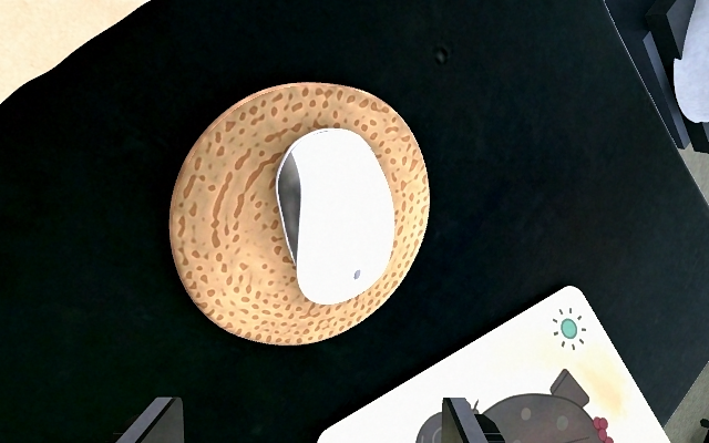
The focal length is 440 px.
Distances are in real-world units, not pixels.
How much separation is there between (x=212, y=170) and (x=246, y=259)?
0.171 ft

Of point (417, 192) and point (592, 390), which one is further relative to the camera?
point (592, 390)

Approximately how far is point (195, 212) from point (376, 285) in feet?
0.403

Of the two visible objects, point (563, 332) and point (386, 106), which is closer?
point (386, 106)

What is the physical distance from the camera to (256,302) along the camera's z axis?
248mm

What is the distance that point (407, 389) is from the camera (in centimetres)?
32.8

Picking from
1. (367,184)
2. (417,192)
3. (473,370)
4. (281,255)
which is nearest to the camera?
(367,184)

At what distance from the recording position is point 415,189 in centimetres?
27.5

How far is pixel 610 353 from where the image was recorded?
14.78 inches

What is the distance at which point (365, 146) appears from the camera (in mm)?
229

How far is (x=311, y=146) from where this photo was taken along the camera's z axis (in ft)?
0.719

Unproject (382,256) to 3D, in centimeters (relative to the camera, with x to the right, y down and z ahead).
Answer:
(1.6, 2.0, 25.0)

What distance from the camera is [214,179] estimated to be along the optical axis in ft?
0.708

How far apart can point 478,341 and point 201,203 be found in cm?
24.4

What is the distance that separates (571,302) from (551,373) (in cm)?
6.4

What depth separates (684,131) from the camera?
0.414 metres

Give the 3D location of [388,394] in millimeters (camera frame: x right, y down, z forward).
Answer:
(25, 127, 324)
